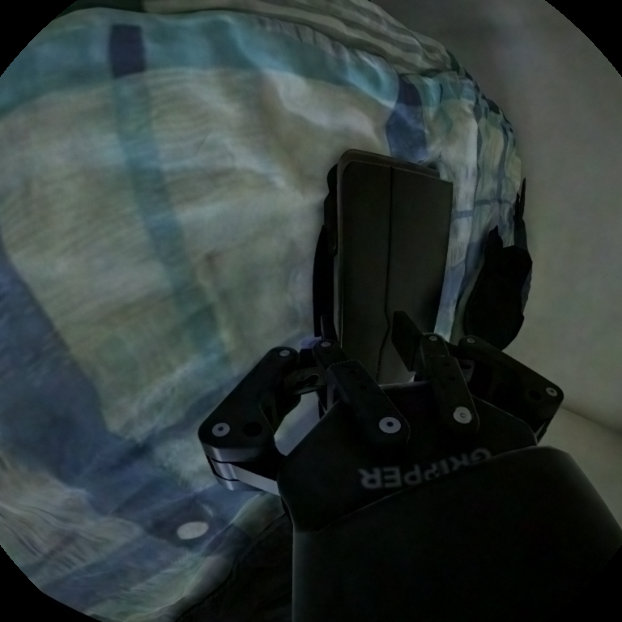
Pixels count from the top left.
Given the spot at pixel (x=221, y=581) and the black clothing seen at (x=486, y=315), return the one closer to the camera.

The spot at pixel (x=221, y=581)

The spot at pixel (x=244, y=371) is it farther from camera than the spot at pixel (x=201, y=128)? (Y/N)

Y

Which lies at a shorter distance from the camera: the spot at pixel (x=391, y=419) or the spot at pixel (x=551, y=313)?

The spot at pixel (x=391, y=419)

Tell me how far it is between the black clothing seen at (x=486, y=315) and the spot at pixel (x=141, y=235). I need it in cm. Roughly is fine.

55 centimeters

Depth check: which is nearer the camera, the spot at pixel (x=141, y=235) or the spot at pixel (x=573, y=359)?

The spot at pixel (x=141, y=235)

